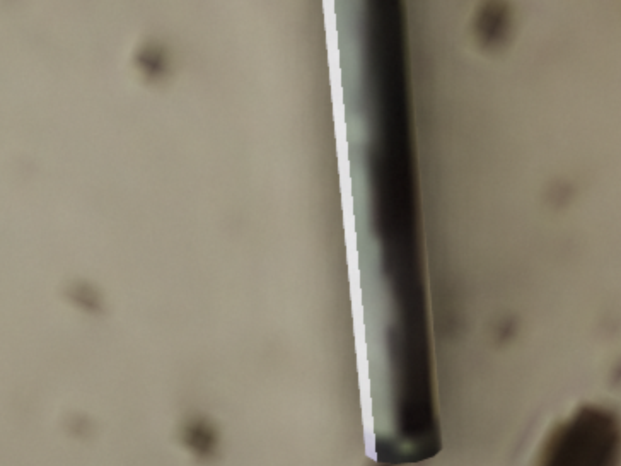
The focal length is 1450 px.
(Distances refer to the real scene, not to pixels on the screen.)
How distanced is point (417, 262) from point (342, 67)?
0.023 metres

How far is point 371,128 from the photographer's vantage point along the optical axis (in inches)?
6.07

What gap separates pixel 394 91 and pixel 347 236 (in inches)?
0.68

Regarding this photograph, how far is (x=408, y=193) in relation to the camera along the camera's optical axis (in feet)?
0.514

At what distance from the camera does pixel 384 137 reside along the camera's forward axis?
154 millimetres

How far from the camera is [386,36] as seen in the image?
152 mm

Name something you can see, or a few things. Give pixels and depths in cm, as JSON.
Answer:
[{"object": "metal pin", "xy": [405, 308], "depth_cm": 15.9}]

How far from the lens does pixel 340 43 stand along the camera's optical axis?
0.502ft

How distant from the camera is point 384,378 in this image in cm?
16.1

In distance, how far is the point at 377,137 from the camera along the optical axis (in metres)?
0.154

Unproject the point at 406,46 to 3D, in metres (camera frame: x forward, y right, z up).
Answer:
(0.154, 0.010, 0.020)

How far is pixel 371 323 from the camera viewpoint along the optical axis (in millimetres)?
160

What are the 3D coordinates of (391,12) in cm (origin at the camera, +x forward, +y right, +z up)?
(15.2, 0.9, 2.3)

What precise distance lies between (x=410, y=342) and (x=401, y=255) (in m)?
0.010
